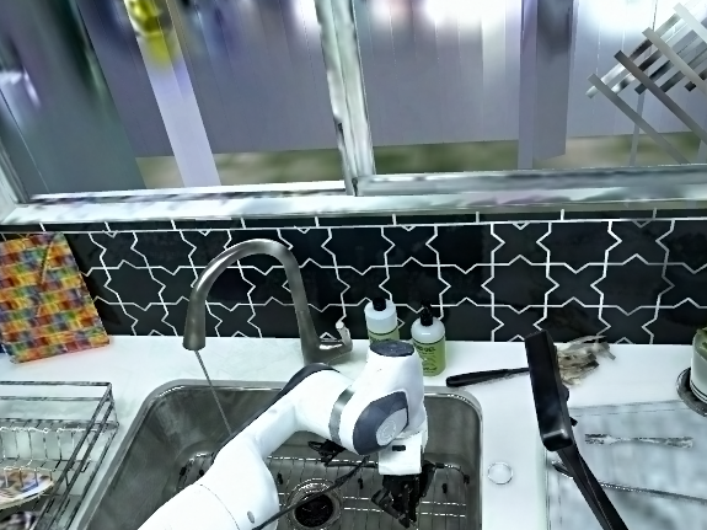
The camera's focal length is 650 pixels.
### At what distance from the camera does the surface at (94, 354) appear?
1.56 metres.

### Can you tell how far the colourful checkered board @ (41, 273) is from the camera?
1.46 metres.

### i need the depth for the sink bottom grid @ (445, 491)
1.40 metres.

